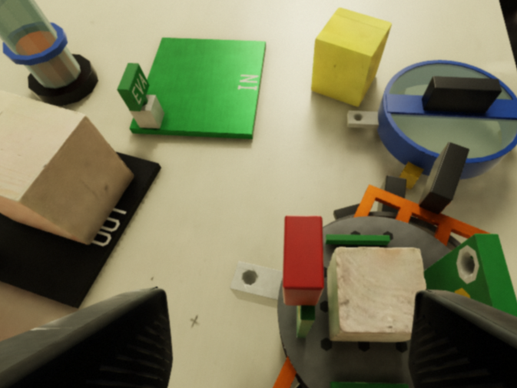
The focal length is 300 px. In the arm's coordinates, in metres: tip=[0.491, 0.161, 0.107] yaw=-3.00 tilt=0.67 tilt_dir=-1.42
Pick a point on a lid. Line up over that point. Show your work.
Lid: at (449, 98)
Where the gripper would land: (290, 351)
Error right in the picture ≈ 0.145 m
Error up in the picture ≈ 0.214 m
Picture right, in the arm's axes = (cos(yaw), sin(yaw)) = (cos(-3.00), sin(-3.00)) = (-0.990, -0.141)
Picture up, in the arm's axes = (-sin(yaw), cos(yaw)) = (0.141, -0.990)
Move = error right · picture right + error up · picture up = 0.145 · (-0.990, -0.141) + 0.214 · (0.141, -0.990) = (-0.113, -0.232) m
New position = tip + move = (0.491, 0.161) + (-0.113, -0.232) = (0.378, -0.071) m
Length of the move = √((-0.113)² + (-0.232)²) = 0.258 m
Lined up before moving (within 0.02 m)? 0.258 ≥ 0.02, so no
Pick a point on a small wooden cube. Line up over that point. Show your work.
Small wooden cube: at (382, 274)
Where the gripper would land: (290, 351)
Error right in the picture ≈ 0.042 m
Error up in the picture ≈ 0.030 m
Picture right, in the arm's axes = (cos(yaw), sin(yaw)) = (cos(-3.00), sin(-3.00)) = (-0.990, -0.141)
Picture up, in the arm's axes = (-sin(yaw), cos(yaw)) = (0.141, -0.990)
Move = error right · picture right + error up · picture up = 0.042 · (-0.990, -0.141) + 0.030 · (0.141, -0.990) = (-0.037, -0.036) m
New position = tip + move = (0.491, 0.161) + (-0.037, -0.036) = (0.454, 0.125) m
Length of the move = √((-0.037)² + (-0.036)²) = 0.052 m
Lined up before moving (within 0.02 m)? 0.052 ≥ 0.02, so no
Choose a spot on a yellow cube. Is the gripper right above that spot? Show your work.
Yellow cube: at (364, 43)
Where the gripper would land: (290, 351)
Error right in the picture ≈ 0.075 m
Error up in the picture ≈ 0.282 m
Picture right, in the arm's axes = (cos(yaw), sin(yaw)) = (cos(-3.00), sin(-3.00)) = (-0.990, -0.141)
Picture up, in the arm's axes = (-sin(yaw), cos(yaw)) = (0.141, -0.990)
Move = error right · picture right + error up · picture up = 0.075 · (-0.990, -0.141) + 0.282 · (0.141, -0.990) = (-0.034, -0.290) m
New position = tip + move = (0.491, 0.161) + (-0.034, -0.290) = (0.457, -0.129) m
Length of the move = √((-0.034)² + (-0.290)²) = 0.292 m
Lined up (within 0.02 m)? 0.292 ≥ 0.02, so no
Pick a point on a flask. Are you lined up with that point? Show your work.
Flask: at (24, 45)
Where the gripper would land: (290, 351)
Error right in the picture ≈ -0.257 m
Error up in the picture ≈ 0.282 m
Picture right, in the arm's axes = (cos(yaw), sin(yaw)) = (cos(-3.00), sin(-3.00)) = (-0.990, -0.141)
Picture up, in the arm's axes = (-sin(yaw), cos(yaw)) = (0.141, -0.990)
Move = error right · picture right + error up · picture up = -0.257 · (-0.990, -0.141) + 0.282 · (0.141, -0.990) = (0.294, -0.243) m
New position = tip + move = (0.491, 0.161) + (0.294, -0.243) = (0.785, -0.082) m
Length of the move = √(0.294² + (-0.243)²) = 0.381 m
Lined up (within 0.02 m)? 0.381 ≥ 0.02, so no
